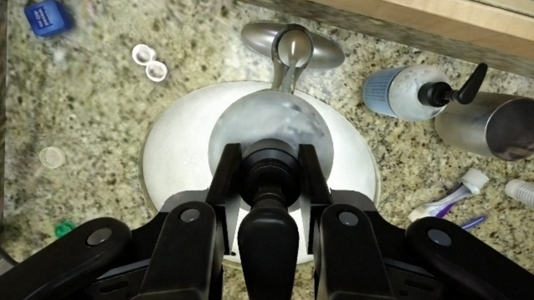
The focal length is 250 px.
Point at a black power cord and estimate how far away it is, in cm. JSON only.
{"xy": [11, 261], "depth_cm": 42.0}
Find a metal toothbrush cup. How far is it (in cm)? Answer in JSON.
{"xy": [494, 117], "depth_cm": 37.2}
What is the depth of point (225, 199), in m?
0.069
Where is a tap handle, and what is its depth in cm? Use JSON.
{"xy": [297, 43], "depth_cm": 29.5}
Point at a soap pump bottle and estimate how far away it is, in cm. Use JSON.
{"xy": [406, 83], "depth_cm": 27.4}
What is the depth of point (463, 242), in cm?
5.2
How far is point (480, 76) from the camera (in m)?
0.213
